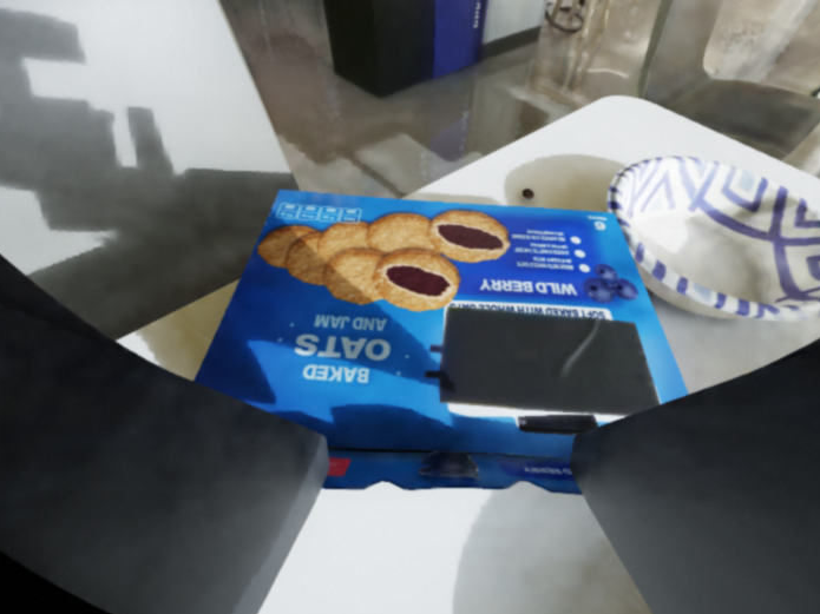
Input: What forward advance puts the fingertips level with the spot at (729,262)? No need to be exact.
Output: The spot at (729,262) is 7 in ahead.
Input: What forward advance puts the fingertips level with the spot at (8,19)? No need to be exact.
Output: The spot at (8,19) is 9 in ahead.
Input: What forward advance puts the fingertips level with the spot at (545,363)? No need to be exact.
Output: The spot at (545,363) is 2 in ahead.
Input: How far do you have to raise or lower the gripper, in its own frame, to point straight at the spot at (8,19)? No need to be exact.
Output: I'd say 8 in up.
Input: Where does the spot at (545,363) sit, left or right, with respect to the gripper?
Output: Confirmed: right.
